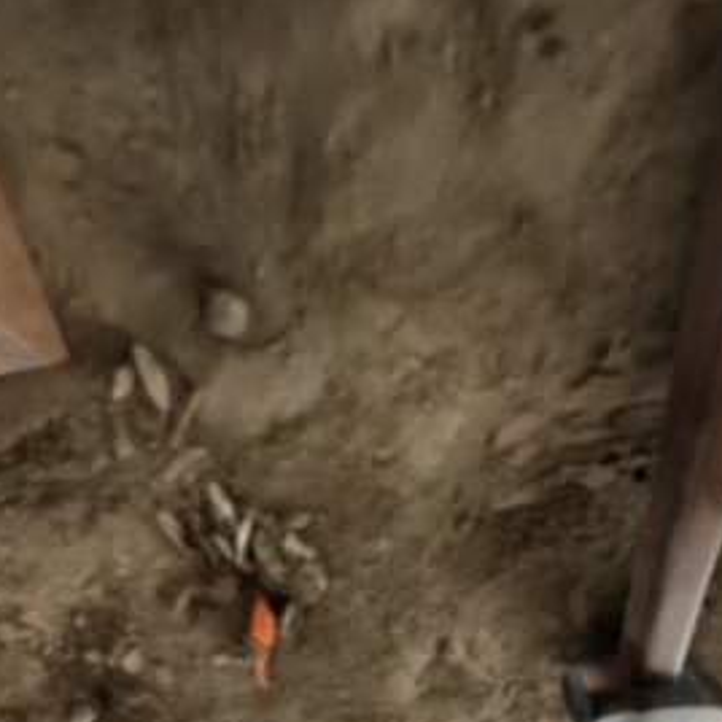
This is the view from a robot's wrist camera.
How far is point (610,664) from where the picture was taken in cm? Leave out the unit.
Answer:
18.6
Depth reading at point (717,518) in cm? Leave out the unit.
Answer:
15.3
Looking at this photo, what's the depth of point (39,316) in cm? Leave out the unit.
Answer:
16.6
